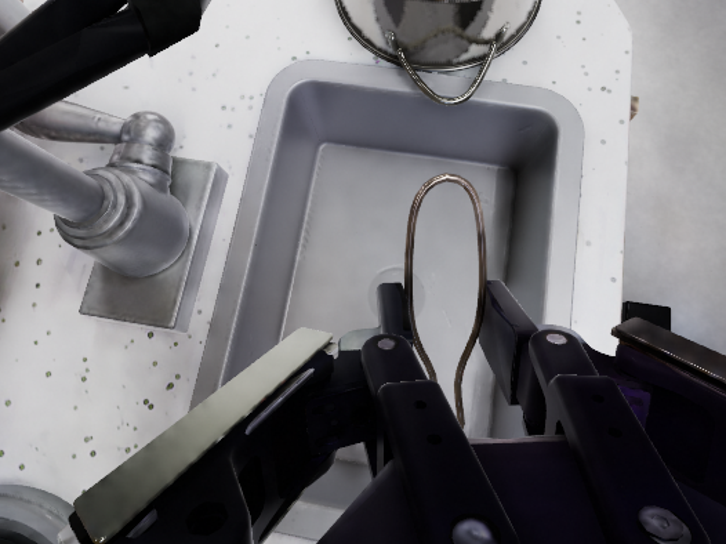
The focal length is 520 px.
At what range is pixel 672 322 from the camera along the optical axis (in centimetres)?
81.7

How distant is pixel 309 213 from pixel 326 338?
0.819ft

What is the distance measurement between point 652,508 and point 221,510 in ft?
0.200

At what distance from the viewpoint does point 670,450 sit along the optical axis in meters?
0.117

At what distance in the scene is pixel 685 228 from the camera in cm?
84.1

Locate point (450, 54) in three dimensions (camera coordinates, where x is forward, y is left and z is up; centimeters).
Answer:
(28.9, -5.1, 12.6)

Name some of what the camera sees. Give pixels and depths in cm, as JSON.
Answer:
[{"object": "tap lever", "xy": [158, 141], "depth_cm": 25.2}]

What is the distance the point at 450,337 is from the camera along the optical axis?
340 millimetres

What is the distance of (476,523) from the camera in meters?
0.072

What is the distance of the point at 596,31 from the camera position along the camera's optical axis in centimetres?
30.1

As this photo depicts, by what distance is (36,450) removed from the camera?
278mm

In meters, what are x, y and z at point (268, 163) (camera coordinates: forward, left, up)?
(0.296, 0.054, 0.063)

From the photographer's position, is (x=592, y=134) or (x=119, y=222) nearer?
(x=119, y=222)

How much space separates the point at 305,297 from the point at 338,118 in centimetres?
12.1

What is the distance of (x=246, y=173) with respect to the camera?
298mm

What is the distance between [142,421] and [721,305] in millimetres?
868

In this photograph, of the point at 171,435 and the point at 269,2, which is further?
the point at 269,2

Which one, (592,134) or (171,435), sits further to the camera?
(592,134)
